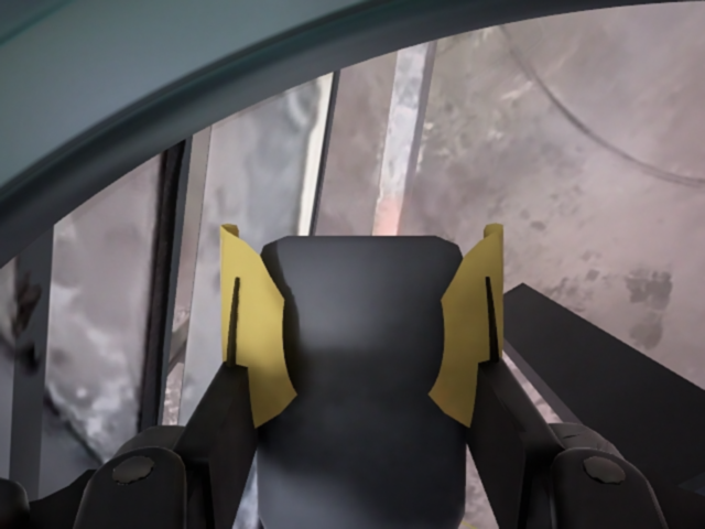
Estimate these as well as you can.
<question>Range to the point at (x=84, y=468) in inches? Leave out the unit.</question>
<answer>9.4</answer>
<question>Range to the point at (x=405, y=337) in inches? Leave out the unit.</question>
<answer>3.8</answer>
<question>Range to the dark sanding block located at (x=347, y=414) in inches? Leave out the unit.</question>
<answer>3.9</answer>
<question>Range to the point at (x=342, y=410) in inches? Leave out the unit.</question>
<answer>3.9</answer>
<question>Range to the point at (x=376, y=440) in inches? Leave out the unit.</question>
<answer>3.9</answer>
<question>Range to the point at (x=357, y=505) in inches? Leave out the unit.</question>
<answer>4.0</answer>
